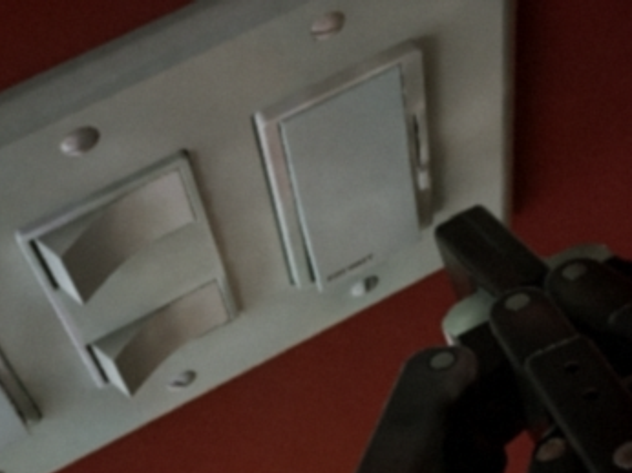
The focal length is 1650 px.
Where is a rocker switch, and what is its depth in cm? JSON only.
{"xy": [105, 247], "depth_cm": 29.5}
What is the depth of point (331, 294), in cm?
36.6
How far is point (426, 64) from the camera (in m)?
0.310
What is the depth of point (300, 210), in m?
0.322
